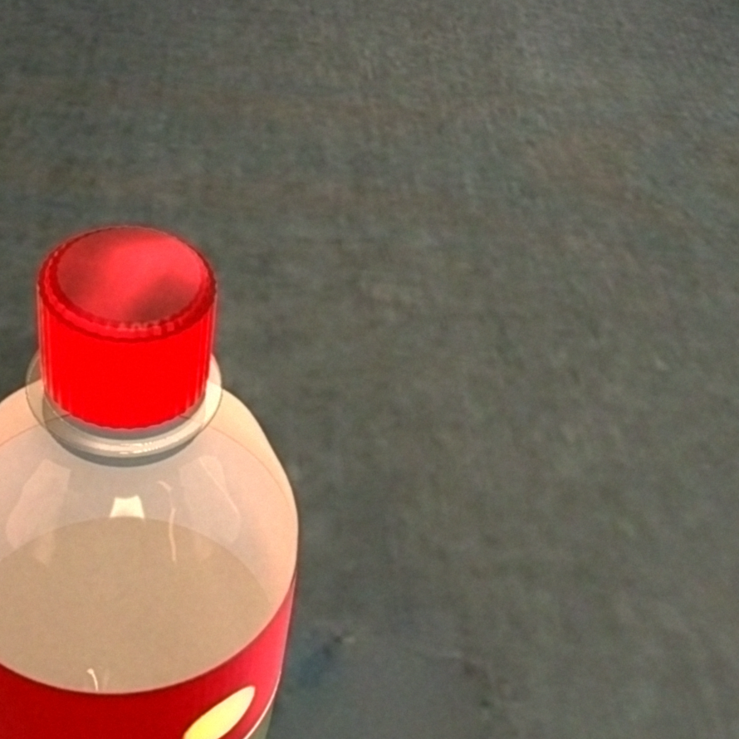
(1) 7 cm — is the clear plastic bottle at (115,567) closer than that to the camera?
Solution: Nope.
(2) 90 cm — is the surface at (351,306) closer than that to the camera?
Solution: Yep.
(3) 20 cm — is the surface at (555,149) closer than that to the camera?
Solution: Nope.
